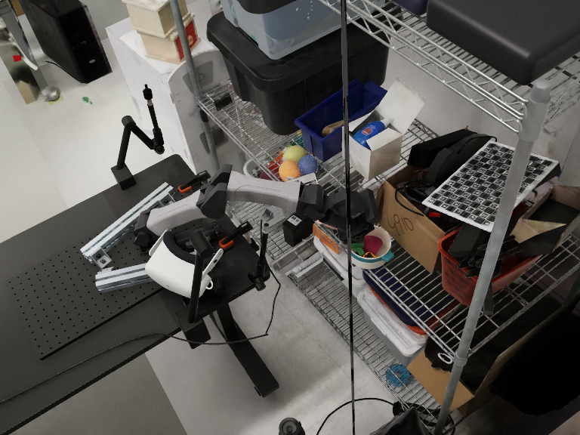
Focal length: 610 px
Say whether the white cardboard box near (401,95) is located less than 0.8 metres from the camera that shot this.
no
Is the point at (63,254) farther from the camera than the point at (216,322), or is it the other way around? Reply in plain English.
Ranking the point at (63,254) and the point at (216,322) by depth, the farther comes out as the point at (216,322).
How far do you reckon the point at (214,102) is from the point at (63,254)? Reply in plain English.
From the point at (214,102) to the point at (63,254) it is 0.75 metres.
How far are the white cardboard box near (401,95) and the point at (30,408) from each other? Reply in plain English.
The point at (30,408) lies at a distance from the white cardboard box near (401,95) of about 1.37 metres.
Compute the depth of the point at (542,32) in camera coordinates. Reply in plain English.
The point at (542,32) appears at a camera distance of 0.92 metres.
What's the distance to the point at (214,102) from the camera position? Reply in plain English.
Looking through the camera, the point at (214,102) is about 2.20 metres away.
How far does the point at (30,408) lie from the point of view of this shot? Reply in plain English.
The camera's distance to the point at (30,408) comes out to 1.55 metres.
